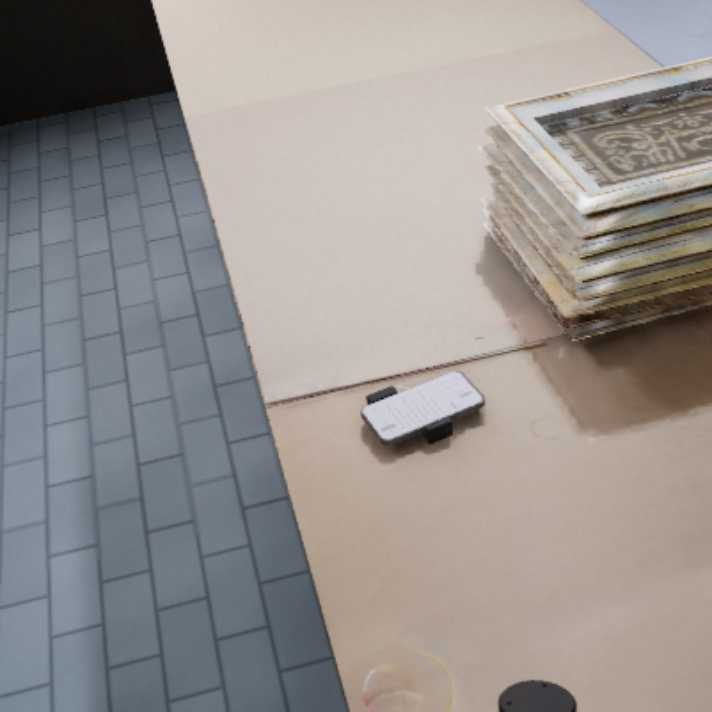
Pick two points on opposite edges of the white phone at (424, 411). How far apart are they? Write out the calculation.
Actual size ≈ 13.7 cm
Endpoints: (367, 425), (484, 397)
Apparent size = √((484 − 367)² + (425 − 397)²) = 120 px
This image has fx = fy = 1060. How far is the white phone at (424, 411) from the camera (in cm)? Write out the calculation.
Distance = focal length × actual size / apparent size = 1060 × 13.7 / 120 = 121.0 cm
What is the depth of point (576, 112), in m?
1.36
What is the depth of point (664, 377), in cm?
123.3
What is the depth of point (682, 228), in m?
1.20
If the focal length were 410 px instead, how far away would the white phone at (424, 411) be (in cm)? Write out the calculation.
Distance = focal length × actual size / apparent size = 410 × 13.7 / 120 = 46.8 cm
